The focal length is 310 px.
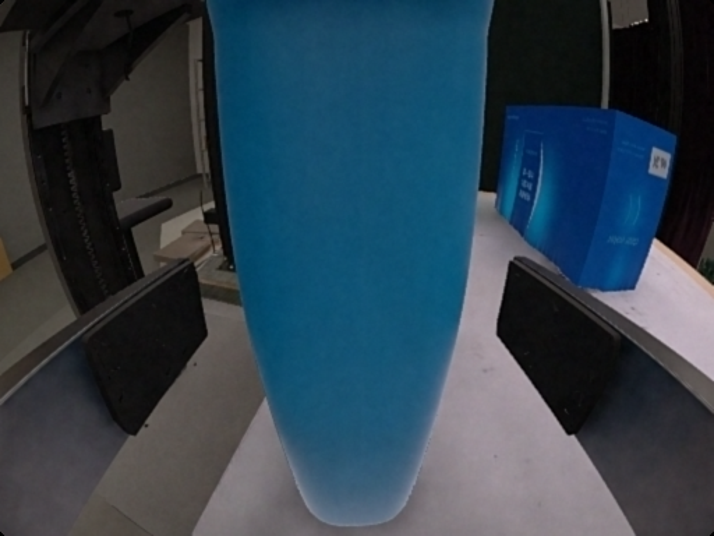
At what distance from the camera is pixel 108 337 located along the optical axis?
0.136 feet

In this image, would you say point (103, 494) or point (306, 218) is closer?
point (306, 218)

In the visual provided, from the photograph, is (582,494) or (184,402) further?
(184,402)

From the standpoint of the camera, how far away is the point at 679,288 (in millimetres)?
228

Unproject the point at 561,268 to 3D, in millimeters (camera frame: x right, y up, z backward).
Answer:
(203, -1, -257)

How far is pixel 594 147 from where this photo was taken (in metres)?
0.193

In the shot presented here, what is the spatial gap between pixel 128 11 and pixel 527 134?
52.0 centimetres

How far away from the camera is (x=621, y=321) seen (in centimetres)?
4.0

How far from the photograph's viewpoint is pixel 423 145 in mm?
32

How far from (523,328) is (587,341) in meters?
0.024

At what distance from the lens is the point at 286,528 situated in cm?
8.7

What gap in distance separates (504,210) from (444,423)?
1.168 feet

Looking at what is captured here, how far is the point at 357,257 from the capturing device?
36mm

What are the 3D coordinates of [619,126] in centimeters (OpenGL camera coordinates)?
(21.1, 11.4, -16.2)

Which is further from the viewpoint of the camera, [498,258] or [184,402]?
[184,402]

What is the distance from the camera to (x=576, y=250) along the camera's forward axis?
0.232 m

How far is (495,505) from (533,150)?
1.175ft

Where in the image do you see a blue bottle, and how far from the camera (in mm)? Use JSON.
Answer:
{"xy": [333, 243], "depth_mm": 36}

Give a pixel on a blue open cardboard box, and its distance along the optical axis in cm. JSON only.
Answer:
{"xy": [593, 187], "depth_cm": 20.3}
